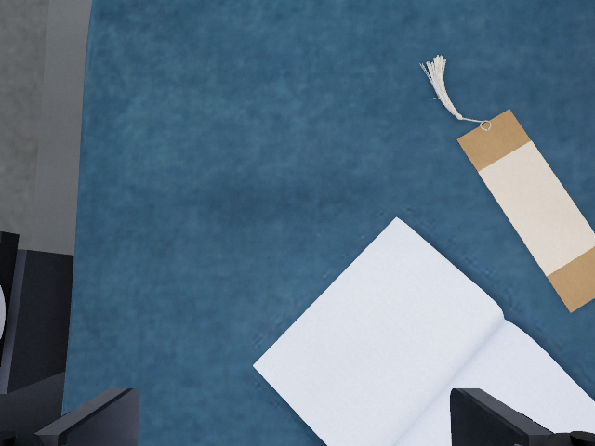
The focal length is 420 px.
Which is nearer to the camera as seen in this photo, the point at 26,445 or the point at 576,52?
the point at 26,445

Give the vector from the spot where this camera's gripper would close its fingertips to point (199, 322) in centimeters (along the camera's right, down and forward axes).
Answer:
(-9.6, 4.3, 29.5)

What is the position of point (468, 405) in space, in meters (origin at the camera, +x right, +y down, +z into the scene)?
(0.042, 0.045, 0.103)

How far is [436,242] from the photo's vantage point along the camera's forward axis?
0.430 m

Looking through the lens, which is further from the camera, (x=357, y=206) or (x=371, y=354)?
(x=357, y=206)

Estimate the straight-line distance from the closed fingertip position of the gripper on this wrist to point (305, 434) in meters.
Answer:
0.318

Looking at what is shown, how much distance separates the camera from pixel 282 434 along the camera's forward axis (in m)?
0.402

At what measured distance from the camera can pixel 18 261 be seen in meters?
0.423

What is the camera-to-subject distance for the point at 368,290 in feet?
1.364

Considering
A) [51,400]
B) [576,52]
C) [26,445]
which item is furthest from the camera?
[51,400]

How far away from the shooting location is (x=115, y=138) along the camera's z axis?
0.440 metres

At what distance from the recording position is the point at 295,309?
0.418 metres

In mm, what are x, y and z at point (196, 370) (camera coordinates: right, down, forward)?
(-98, 144, 409)

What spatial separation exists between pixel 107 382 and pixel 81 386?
0.025 m

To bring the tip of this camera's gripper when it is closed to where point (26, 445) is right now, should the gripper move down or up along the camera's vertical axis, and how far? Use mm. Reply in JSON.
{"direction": "up", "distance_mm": 18}

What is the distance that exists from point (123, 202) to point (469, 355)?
14.90 inches

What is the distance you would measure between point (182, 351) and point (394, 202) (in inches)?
10.26

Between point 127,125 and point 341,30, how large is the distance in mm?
253

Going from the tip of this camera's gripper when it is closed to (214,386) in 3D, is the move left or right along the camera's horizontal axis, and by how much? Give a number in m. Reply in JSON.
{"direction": "left", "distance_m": 0.080}

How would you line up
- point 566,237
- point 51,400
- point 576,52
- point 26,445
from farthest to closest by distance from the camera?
point 51,400
point 576,52
point 566,237
point 26,445

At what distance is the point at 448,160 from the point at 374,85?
112mm

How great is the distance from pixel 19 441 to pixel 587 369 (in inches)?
19.26

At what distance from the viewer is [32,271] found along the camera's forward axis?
435 mm

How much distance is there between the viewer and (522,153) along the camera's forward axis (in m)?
0.442

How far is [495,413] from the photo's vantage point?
9.2 centimetres

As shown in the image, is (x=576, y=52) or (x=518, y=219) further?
(x=576, y=52)

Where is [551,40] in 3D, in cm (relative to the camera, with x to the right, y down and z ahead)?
(28.0, -20.1, 46.2)
